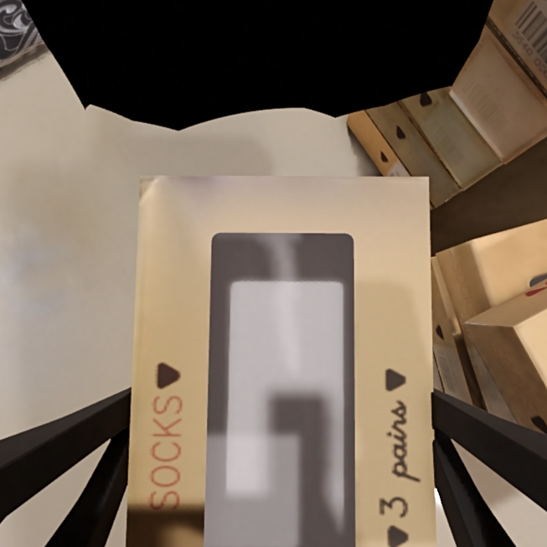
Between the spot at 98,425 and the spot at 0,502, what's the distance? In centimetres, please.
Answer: 2.9 cm
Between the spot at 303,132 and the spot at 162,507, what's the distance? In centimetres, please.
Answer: 25.9 cm
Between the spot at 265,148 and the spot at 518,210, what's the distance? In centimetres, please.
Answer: 20.4 cm
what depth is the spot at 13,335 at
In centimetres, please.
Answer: 27.1 cm
